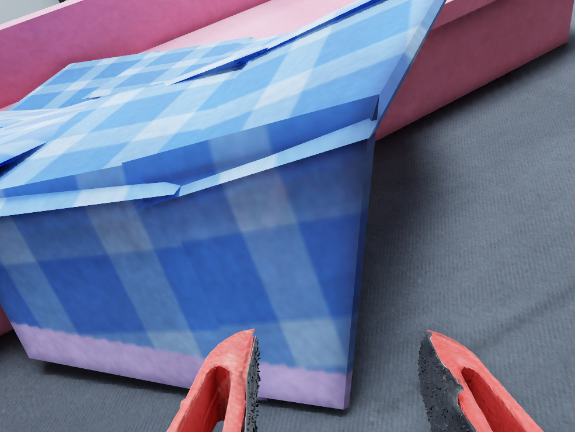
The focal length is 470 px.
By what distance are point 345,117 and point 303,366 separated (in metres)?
0.07

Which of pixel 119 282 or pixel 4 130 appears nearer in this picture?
pixel 119 282

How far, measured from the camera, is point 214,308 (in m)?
0.12

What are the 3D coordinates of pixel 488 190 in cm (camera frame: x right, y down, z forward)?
(7.7, -1.0, 18.0)

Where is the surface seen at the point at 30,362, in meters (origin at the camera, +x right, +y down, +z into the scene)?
(-0.091, 0.052, 0.166)

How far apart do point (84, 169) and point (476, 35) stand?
18.6 centimetres

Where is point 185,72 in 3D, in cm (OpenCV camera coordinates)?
(-5.9, -8.3, 27.2)

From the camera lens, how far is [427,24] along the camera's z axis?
0.370 feet

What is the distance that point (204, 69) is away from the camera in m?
0.17

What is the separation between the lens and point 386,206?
0.611ft

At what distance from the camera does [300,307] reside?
0.365ft

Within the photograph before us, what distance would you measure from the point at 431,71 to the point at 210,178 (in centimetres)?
15.5

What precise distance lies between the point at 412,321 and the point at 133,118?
0.358 ft

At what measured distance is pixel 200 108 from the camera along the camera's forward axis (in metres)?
0.14

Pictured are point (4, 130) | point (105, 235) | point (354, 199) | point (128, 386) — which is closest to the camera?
point (354, 199)

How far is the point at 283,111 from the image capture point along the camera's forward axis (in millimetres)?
108

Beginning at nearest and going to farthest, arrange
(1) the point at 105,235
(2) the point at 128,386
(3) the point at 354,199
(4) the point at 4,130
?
(3) the point at 354,199 → (1) the point at 105,235 → (2) the point at 128,386 → (4) the point at 4,130

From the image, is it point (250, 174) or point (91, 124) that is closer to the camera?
point (250, 174)

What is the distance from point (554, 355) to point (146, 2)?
380mm

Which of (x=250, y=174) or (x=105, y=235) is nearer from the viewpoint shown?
(x=250, y=174)

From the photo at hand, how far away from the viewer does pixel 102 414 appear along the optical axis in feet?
0.47

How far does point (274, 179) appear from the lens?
0.10 meters

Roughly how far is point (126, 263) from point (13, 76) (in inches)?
12.57
